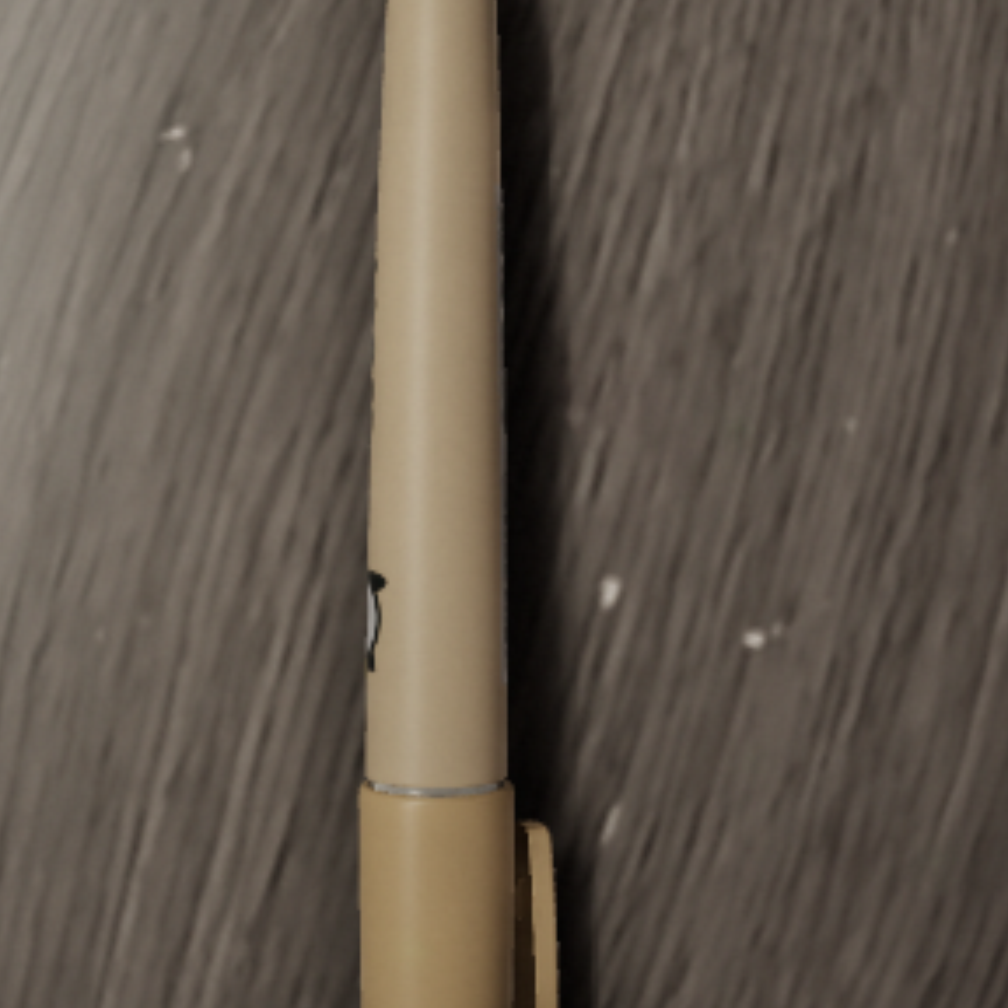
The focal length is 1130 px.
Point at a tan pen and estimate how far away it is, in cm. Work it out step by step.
Position in the image: (456, 159)
Edge pixels: (374, 346), (504, 346)
Size in pixels = 504 - 374 = 130 px
Physical size ~ 1.1 cm
Distance from the camera = focal length * physical size / size in pixels = 1130 * 1.1 / 130 = 9.6 cm
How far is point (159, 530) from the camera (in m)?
0.102
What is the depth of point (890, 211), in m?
0.103
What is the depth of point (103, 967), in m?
0.101
